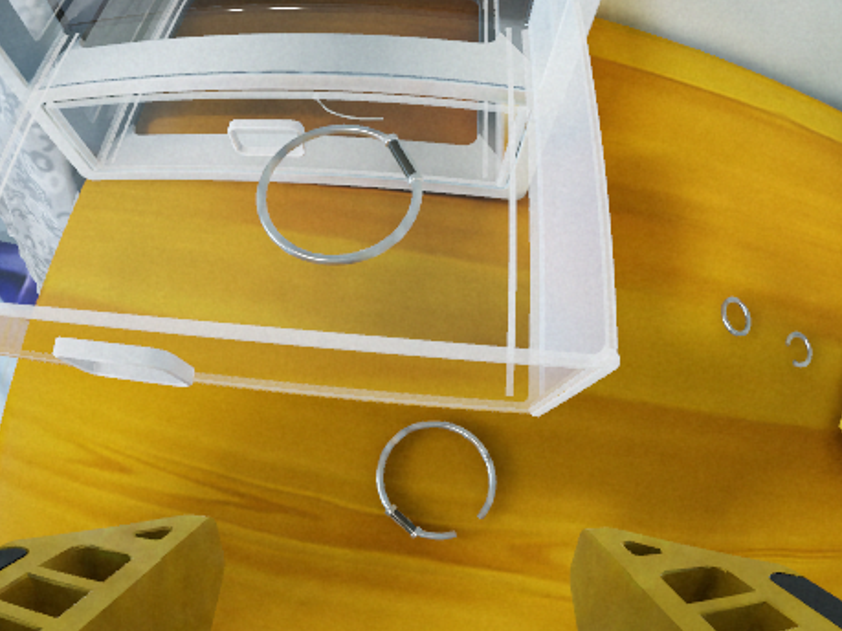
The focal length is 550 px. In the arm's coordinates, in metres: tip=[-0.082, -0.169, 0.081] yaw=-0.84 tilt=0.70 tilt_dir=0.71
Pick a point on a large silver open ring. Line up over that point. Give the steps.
Large silver open ring: pixel (402, 518)
Going straight down, the gripper lands at: (395, 520)
Gap right in the picture ≈ 0.003 m
Gap up in the picture ≈ 0.002 m
Picture right, in the arm's axes = (cos(yaw), sin(yaw)) = (cos(-0.84), sin(-0.84)) = (0.667, -0.745)
Picture up, in the arm's axes = (-sin(yaw), cos(yaw)) = (0.745, 0.667)
Move = gap right × picture right + gap up × picture up = 0.003 × (0.667, -0.745) + 0.002 × (0.745, 0.667) = (0.003, -0.001) m
Target = tip + move = (-0.082, -0.169) + (0.003, -0.001) = (-0.079, -0.170) m
Distance to move = √(0.003² + (-0.001)²) = 0.003 m
Lined up to begin with (within 0.02 m)? 0.003 < 0.02, so yes
